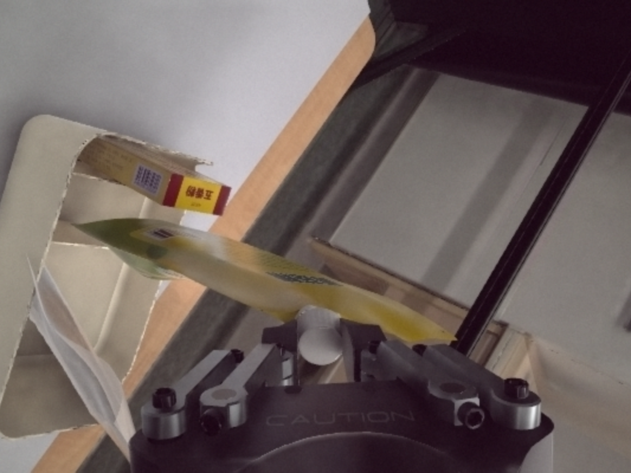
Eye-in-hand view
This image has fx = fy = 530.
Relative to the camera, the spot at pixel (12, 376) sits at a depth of 17 inches.
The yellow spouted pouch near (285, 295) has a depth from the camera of 10 inches.
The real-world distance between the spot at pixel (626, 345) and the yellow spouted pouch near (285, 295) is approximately 50 inches.
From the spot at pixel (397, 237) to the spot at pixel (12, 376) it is 51 inches.
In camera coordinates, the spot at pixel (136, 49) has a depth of 17 inches.
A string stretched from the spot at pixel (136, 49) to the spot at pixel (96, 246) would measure 7 inches.
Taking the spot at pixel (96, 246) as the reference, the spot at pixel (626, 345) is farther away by 34 inches.
